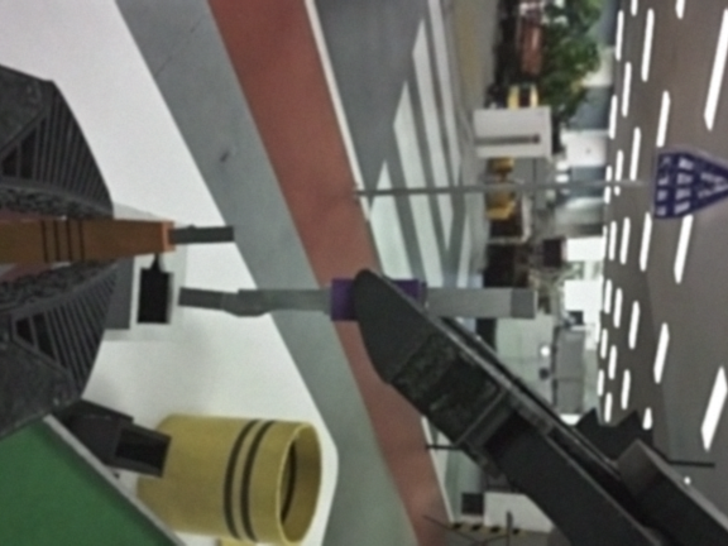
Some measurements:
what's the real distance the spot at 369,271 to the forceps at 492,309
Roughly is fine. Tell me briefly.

Roughly 5 cm.

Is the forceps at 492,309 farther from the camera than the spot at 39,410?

yes

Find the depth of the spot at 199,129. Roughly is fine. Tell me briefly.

Somewhere near 205 cm.

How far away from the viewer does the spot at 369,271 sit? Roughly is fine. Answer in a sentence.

It's about 27 cm away.

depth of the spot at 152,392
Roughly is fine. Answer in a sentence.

It's 46 cm away.

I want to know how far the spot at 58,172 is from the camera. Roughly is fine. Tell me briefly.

Depth: 15 cm.

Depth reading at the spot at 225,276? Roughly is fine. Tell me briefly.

56 cm, roughly.

